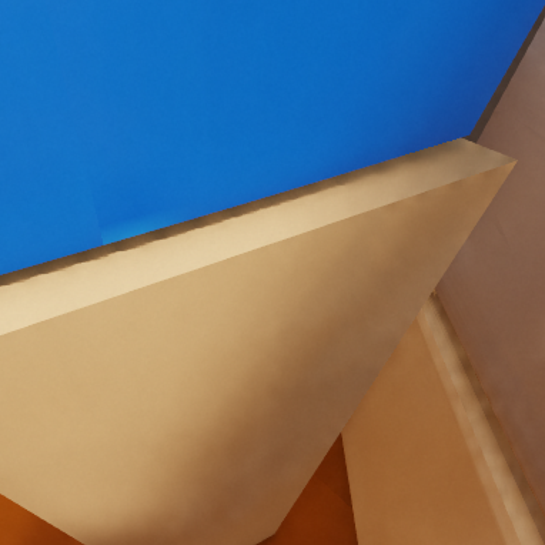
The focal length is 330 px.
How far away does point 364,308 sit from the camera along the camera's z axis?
12.3cm

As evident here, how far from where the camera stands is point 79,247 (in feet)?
0.204

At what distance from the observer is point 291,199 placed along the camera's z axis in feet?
0.309

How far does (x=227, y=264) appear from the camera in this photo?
0.073 m

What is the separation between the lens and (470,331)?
303mm

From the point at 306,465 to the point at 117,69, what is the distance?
251 millimetres

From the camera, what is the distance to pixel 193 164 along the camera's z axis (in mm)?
69

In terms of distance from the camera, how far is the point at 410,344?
0.386 m

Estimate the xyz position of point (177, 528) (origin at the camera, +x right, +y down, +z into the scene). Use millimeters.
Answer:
(-59, 161, 168)

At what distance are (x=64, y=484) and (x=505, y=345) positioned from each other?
282 mm

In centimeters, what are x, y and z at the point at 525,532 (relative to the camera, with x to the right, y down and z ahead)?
(15.0, 16.7, 22.2)

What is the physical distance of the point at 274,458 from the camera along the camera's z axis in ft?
0.587

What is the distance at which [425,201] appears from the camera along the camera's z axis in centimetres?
10.4

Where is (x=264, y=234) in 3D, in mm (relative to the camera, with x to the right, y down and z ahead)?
(-4, -6, 80)

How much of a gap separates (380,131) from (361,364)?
0.095 meters

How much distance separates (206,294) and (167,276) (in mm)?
11

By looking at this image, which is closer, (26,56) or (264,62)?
(26,56)

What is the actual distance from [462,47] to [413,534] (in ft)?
1.235
